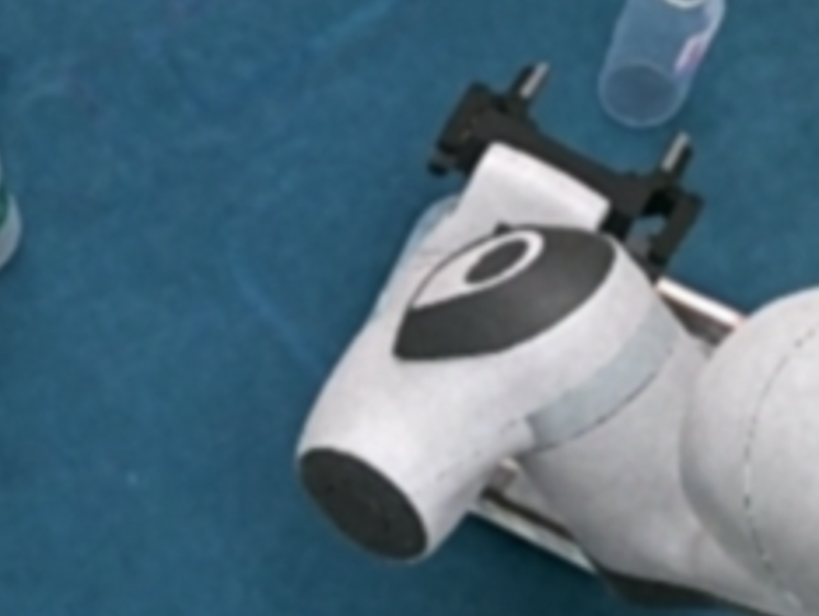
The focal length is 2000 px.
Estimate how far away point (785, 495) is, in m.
0.60
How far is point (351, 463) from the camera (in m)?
0.88
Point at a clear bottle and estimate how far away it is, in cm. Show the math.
Pixel: (638, 96)
Edge pixels: (616, 26), (695, 62)
Span in pixels = √((695 − 616)² + (62 − 26)²) = 87 px
Actual span ≈ 5.3 cm
Distance from the camera = focal length × actual span / span in pixels = 2000 × 5.3 / 87 = 121.8 cm
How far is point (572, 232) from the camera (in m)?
0.87
